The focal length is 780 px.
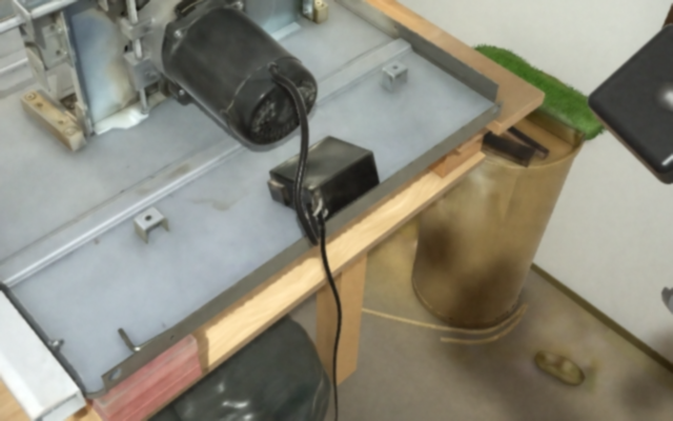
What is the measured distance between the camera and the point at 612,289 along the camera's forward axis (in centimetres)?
179.3

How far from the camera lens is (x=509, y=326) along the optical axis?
1.85 m

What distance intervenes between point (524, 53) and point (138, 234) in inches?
42.01

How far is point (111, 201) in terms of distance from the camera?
82.5 cm

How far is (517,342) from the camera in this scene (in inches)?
72.20

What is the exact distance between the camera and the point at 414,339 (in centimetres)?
183.2

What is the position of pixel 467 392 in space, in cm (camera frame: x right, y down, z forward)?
(29.4, 40.7, 174.9)

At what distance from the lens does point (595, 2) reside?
1.42 meters

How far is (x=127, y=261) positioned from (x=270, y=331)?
0.76m

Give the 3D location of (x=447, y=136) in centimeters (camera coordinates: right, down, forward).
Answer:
(12.9, -8.6, 90.9)

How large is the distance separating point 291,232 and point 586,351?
1.24m

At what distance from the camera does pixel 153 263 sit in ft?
2.54

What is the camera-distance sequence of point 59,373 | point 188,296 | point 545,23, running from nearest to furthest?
point 59,373 → point 188,296 → point 545,23

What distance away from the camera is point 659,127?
0.28m

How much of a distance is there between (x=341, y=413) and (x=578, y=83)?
33.63 inches

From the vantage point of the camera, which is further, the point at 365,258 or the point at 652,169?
the point at 365,258

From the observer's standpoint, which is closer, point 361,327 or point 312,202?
point 312,202
